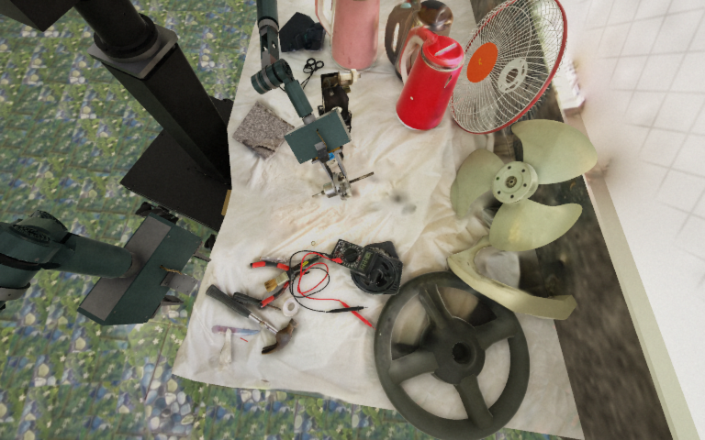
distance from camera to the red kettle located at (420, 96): 82.4cm
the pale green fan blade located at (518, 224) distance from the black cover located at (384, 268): 37.2cm
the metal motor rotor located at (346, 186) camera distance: 79.4cm
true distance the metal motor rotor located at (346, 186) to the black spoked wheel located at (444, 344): 48.1cm
